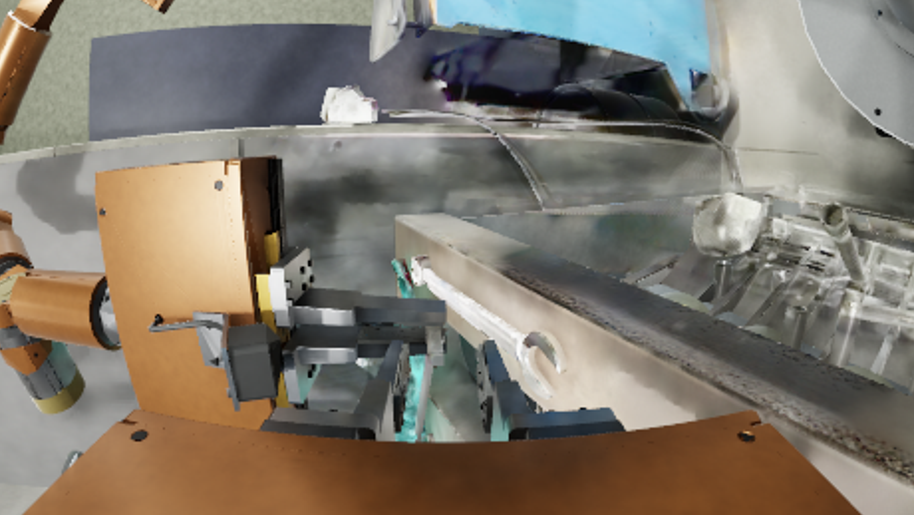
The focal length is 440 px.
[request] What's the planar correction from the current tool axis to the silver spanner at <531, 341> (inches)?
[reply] 2.0 inches to the right, 1.2 inches down.
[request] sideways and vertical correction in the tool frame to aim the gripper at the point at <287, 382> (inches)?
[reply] 2.8 inches to the left, 0.8 inches down.
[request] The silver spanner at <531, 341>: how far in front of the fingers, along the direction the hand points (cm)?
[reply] 7.9 centimetres.
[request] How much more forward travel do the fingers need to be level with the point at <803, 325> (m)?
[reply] 0.056 metres.
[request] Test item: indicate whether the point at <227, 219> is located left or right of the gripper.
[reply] Left.
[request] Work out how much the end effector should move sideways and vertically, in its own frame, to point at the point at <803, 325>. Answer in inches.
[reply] 9.6 inches to the right, 1.0 inches down.
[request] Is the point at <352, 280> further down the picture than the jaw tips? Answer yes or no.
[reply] No.
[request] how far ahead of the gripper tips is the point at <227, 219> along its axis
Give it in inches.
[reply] 0.3 inches.
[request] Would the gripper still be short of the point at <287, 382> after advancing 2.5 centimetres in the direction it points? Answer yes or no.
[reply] No.
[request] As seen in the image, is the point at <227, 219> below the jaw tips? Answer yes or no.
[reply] No.
